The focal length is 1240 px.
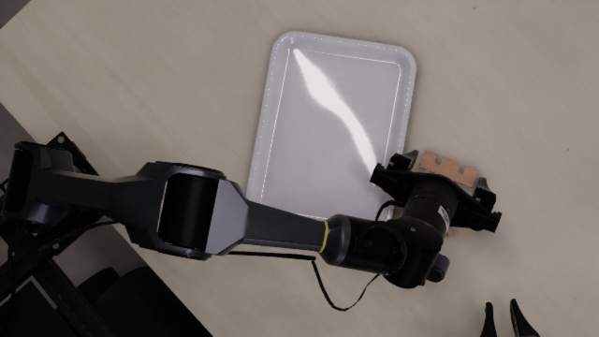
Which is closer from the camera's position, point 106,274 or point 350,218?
point 350,218

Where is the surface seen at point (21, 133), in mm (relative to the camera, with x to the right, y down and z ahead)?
(-553, -70, 2467)

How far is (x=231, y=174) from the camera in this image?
1647 millimetres

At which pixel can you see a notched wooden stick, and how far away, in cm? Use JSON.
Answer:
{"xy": [469, 177], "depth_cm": 160.6}

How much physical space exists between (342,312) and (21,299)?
1.408 feet

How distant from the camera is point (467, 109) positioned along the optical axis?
63.93 inches

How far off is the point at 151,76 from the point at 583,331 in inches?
26.01

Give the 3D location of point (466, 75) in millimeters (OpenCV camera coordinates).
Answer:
(220, -123, 1630)

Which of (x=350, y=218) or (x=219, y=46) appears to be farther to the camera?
(x=219, y=46)

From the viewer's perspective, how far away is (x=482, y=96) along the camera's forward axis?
63.93 inches

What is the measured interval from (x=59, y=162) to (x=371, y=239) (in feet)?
1.295

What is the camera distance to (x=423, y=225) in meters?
1.378

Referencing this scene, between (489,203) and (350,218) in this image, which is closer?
(350,218)

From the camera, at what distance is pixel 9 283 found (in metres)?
1.635

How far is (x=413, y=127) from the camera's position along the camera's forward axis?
1629mm

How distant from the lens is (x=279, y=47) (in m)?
1.649

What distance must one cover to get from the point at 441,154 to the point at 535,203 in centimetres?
13.7

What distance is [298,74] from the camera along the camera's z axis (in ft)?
5.415
